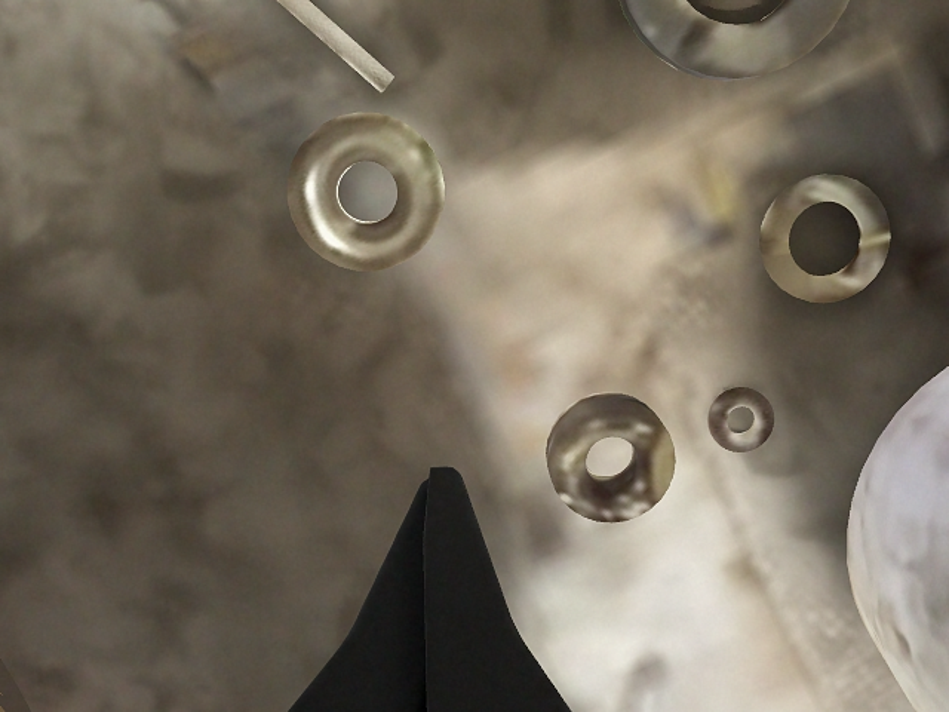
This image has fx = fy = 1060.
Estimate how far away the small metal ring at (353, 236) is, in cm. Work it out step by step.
Actual size ≈ 4.0 cm
Edge pixels: (366, 112), (366, 271)
Apparent size = 271 - 112 = 159 px
Depth = focal length · actual size / apparent size = 1060 · 4.0 / 159 = 26.7 cm
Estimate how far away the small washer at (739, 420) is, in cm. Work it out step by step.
Actual size ≈ 1.8 cm
Edge pixels: (717, 442), (764, 396)
Apparent size = √((764 - 717)² + (442 - 396)²) = 66 px
Depth = focal length · actual size / apparent size = 1060 · 1.8 / 66 = 28.9 cm
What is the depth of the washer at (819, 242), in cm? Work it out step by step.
Actual size ≈ 3.4 cm
Edge pixels: (778, 284), (871, 191)
Apparent size = √((871 - 778)² + (284 - 191)²) = 132 px
Depth = focal length · actual size / apparent size = 1060 · 3.4 / 132 = 27.3 cm
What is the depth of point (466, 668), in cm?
8.6
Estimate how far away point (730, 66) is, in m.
0.27
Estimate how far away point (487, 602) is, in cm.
9.5
